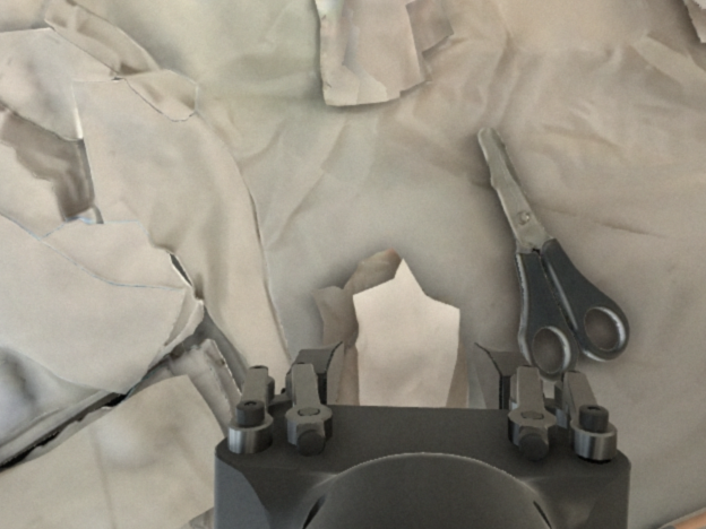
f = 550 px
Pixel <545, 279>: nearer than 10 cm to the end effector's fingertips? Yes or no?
yes
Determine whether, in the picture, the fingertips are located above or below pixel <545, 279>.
below
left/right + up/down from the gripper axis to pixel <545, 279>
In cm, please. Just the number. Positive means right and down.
6.9, -2.5
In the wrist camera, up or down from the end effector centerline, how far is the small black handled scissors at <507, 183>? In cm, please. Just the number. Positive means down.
-7.2
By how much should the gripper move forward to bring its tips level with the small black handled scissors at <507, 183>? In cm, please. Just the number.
4.6
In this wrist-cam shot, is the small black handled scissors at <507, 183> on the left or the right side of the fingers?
right
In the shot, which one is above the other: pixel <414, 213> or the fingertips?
pixel <414, 213>
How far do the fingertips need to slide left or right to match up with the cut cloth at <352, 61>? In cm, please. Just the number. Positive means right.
-2.8
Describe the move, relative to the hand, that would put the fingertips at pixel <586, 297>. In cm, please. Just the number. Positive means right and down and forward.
8.8, -1.6, 3.1
